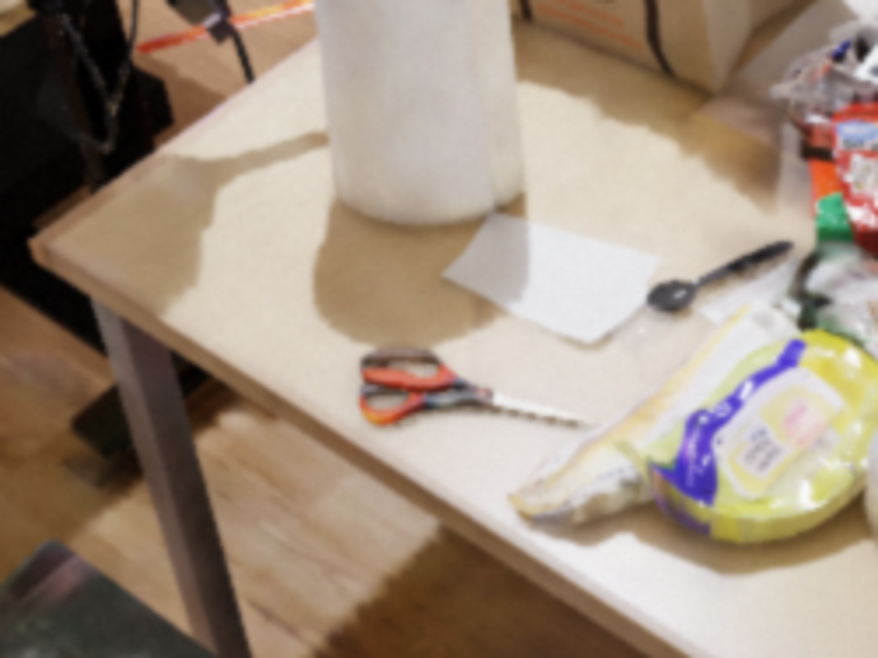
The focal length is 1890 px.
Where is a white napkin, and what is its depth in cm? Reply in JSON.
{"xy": [547, 281], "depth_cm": 163.0}
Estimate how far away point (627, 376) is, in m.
1.545
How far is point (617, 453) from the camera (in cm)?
145.4
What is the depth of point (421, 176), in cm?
165.9
